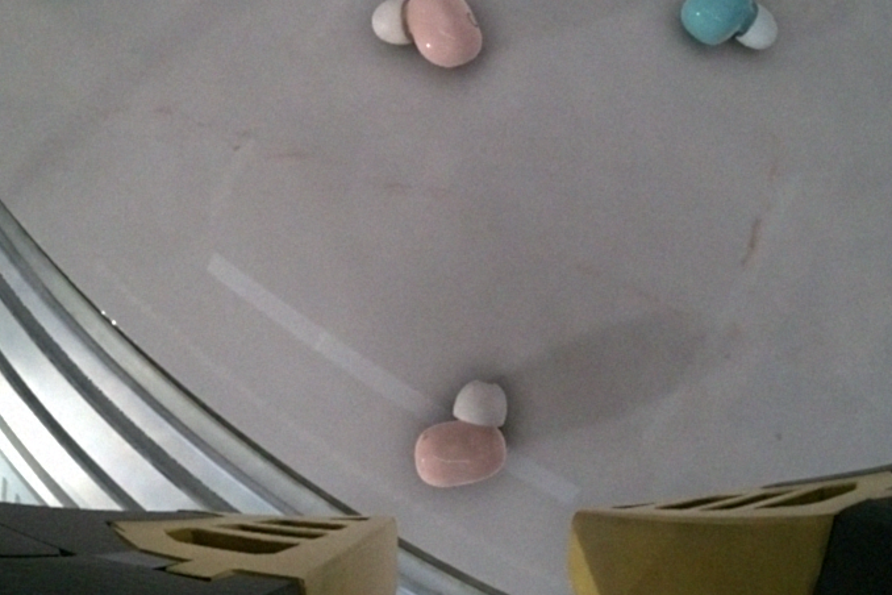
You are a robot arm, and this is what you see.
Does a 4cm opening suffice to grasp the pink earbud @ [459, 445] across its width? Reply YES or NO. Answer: YES.
